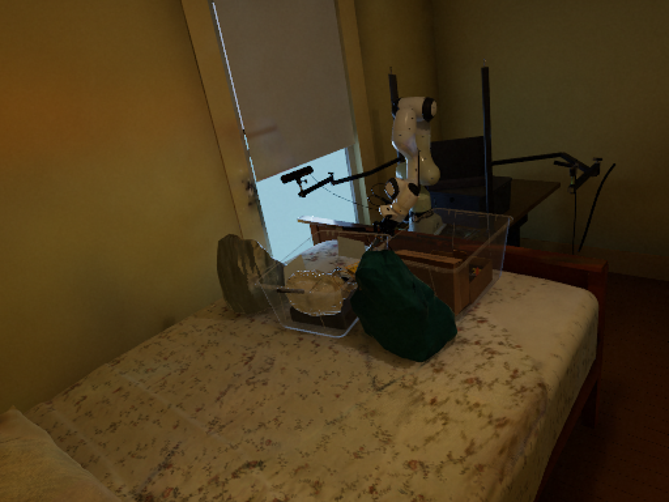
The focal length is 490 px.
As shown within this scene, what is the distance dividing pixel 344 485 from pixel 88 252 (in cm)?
155.3

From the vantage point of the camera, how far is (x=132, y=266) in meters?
2.320

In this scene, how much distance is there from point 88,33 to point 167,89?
1.270 ft

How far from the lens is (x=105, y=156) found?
214.5 cm

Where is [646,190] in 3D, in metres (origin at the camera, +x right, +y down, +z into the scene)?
(1.990, -0.388, 3.121)

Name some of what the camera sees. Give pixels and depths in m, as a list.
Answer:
- dark green bag (417, 314): 1.594 m

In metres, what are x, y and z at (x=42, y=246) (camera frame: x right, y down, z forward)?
(-1.217, -0.019, 2.036)

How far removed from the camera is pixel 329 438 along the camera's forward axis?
143.5 cm

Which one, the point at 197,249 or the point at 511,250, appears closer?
the point at 511,250

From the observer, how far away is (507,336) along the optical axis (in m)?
1.730

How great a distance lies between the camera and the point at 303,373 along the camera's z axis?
1750 mm

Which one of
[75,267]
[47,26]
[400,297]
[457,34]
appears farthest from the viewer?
[457,34]

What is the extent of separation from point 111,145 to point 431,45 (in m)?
2.459

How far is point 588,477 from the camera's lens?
2.038 metres

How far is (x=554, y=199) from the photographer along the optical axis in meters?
3.522

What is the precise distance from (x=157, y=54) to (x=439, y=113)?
2.281 metres

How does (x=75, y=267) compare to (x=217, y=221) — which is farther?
(x=217, y=221)

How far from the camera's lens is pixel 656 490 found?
6.356 feet
